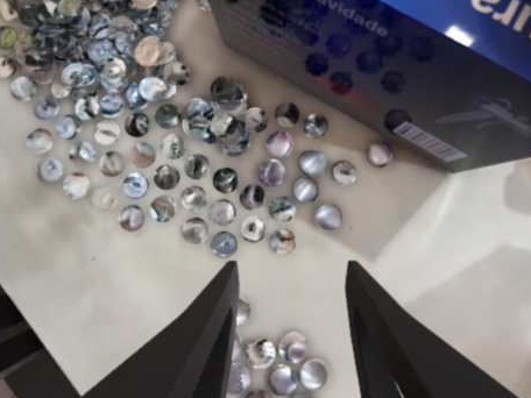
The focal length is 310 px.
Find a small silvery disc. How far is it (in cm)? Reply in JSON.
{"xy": [326, 221], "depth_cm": 23.8}
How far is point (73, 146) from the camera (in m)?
0.24
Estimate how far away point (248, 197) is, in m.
0.24
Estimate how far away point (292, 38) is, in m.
0.19
